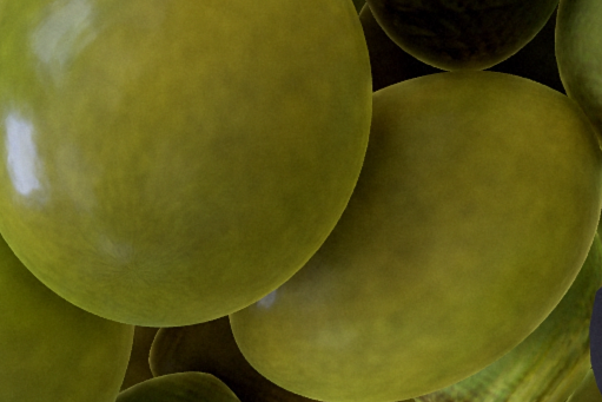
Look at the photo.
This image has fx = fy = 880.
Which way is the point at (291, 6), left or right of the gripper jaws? The point at (291, 6)? right.
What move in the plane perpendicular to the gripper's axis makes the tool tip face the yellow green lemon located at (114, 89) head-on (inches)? 0.3 in left and 0.2 in up to line up with the yellow green lemon located at (114, 89).
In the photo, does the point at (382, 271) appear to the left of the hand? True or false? false
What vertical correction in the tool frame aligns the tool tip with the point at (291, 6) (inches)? Just 0.4 in up.
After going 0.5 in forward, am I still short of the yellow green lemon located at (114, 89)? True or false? true
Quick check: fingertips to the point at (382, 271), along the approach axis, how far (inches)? About 2.0 in along the axis.
